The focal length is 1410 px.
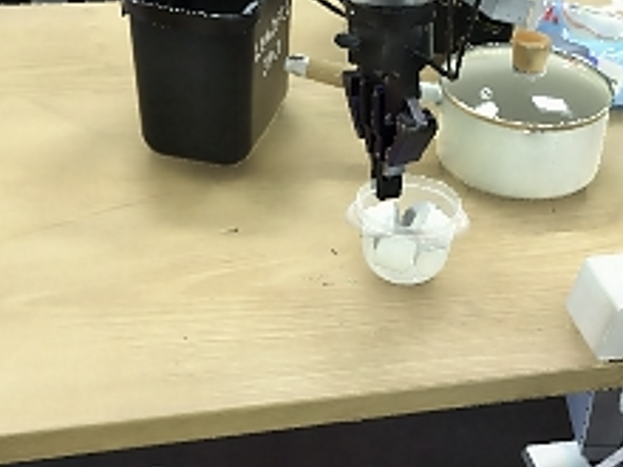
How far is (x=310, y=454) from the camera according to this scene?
2.132 metres

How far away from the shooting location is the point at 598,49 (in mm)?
1482

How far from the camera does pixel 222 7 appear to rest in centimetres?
146.6

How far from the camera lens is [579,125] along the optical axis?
1.302 meters

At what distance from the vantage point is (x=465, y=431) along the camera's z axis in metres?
2.183

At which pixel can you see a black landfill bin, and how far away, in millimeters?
[176, 35], 1290 millimeters

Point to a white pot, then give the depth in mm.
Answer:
[468, 159], 1341 mm

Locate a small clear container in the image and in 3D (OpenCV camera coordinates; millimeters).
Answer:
(417,250), at (88, 14, 1164)

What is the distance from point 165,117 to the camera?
134.4 centimetres
